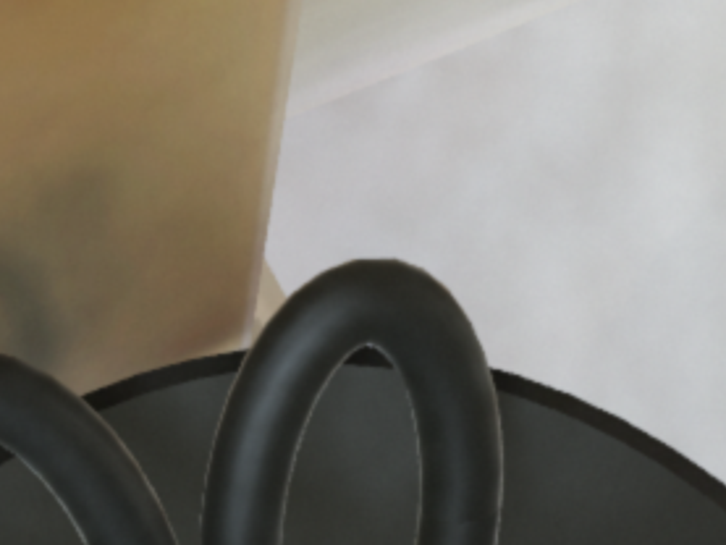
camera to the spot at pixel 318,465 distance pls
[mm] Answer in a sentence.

The camera is 171 mm from the spot at pixel 318,465.

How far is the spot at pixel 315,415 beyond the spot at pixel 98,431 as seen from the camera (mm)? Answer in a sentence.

It's 35 mm deeper.

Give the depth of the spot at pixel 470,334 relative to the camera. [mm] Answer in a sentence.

That's 133 mm.

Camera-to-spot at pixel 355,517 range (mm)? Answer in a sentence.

The depth is 190 mm.

